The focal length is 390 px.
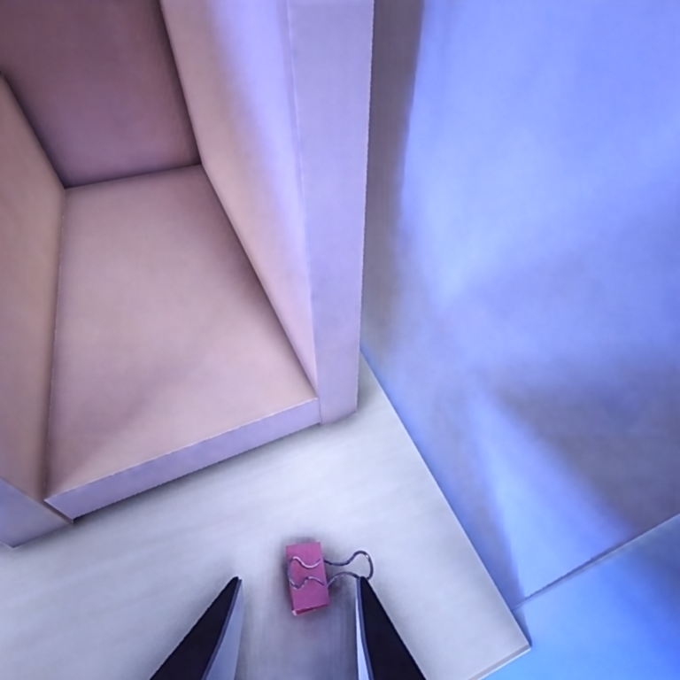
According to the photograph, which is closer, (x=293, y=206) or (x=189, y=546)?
(x=293, y=206)

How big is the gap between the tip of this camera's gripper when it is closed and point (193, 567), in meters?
0.036

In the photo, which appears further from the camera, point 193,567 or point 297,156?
point 193,567

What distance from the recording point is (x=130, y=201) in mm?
216

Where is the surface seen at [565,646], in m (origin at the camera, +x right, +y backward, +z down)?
(0.049, -0.085, 0.067)

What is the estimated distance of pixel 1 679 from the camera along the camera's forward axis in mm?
93

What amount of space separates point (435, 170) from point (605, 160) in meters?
0.039

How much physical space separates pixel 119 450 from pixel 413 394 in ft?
0.298

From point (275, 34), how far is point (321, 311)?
56 mm

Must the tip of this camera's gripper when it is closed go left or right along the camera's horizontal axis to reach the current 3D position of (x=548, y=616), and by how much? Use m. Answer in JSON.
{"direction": "right", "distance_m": 0.056}

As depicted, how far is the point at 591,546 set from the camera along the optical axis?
7.1 cm

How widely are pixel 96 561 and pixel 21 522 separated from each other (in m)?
0.022

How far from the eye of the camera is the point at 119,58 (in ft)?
0.656

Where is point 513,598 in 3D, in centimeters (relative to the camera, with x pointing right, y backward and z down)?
(4.6, -10.4, 6.9)

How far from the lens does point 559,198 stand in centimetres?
5.8

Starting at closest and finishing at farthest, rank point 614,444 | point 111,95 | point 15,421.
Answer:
point 614,444, point 15,421, point 111,95

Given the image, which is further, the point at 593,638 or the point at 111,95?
the point at 111,95

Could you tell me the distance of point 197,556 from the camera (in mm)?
111

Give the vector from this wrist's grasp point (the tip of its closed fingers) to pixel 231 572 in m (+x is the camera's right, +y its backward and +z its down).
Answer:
(-0.021, -0.016, 0.003)

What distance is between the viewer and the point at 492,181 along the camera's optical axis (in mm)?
69

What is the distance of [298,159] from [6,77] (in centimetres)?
21.4

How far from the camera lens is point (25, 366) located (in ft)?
0.391

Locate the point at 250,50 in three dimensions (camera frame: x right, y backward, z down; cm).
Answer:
(-1.8, -7.8, -5.8)

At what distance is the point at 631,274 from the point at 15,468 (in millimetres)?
135

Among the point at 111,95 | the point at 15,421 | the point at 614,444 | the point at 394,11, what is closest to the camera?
the point at 614,444

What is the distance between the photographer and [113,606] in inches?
4.07

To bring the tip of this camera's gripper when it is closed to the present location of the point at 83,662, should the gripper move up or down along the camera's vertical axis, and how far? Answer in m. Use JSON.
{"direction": "down", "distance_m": 0.017}
